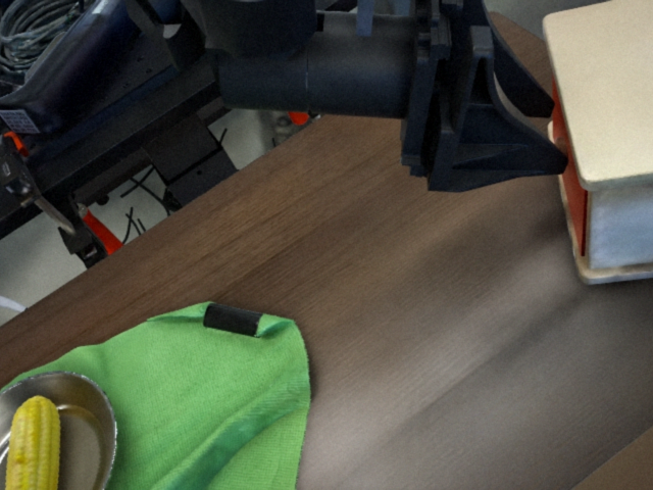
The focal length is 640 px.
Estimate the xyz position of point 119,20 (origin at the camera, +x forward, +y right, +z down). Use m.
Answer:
(0.631, -0.200, -0.217)

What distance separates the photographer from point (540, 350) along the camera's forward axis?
1.357ft

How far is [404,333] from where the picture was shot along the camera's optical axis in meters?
0.45

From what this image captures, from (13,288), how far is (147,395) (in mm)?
1297

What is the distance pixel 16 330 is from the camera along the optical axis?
1.836ft

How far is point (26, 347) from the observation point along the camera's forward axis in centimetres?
54.6

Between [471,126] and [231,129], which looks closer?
[471,126]

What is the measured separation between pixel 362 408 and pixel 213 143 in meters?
0.43

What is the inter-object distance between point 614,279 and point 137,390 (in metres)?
0.35

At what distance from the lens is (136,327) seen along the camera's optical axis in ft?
1.70

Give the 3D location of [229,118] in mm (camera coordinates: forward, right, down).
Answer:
(1727, -260, -337)

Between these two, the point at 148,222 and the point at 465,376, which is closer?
the point at 465,376

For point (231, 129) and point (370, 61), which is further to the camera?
point (231, 129)

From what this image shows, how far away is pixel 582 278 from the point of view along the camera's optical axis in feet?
1.40

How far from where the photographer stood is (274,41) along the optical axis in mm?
307

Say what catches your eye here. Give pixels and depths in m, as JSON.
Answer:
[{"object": "yellow corn", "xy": [40, 459], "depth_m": 0.441}]

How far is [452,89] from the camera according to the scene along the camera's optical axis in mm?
410

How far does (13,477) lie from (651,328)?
1.397 ft
